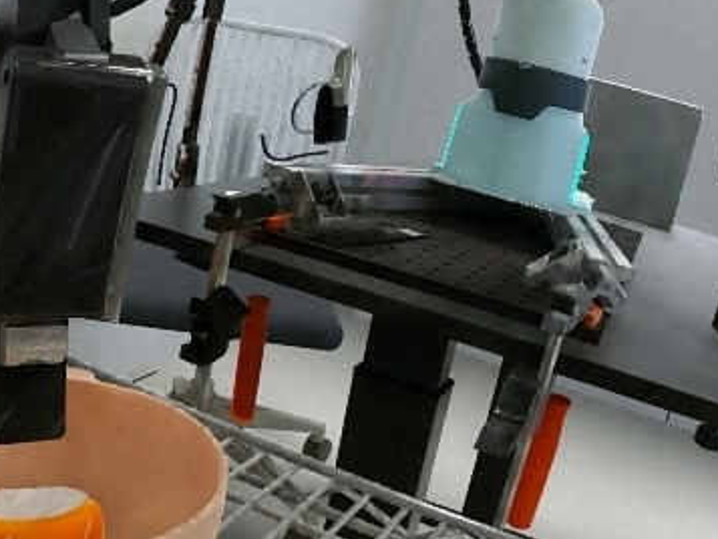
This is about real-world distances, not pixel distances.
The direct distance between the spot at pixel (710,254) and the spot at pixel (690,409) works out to 73.3 cm.
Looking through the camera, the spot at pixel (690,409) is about 49.4 cm away.
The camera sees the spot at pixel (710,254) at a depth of 114.4 cm.
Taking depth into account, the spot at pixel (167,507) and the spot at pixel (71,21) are 20.5 cm apart.
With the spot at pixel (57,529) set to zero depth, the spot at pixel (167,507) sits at 4.9 cm.
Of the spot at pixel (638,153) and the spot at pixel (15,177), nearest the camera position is the spot at pixel (15,177).
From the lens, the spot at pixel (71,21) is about 16.4 cm away.
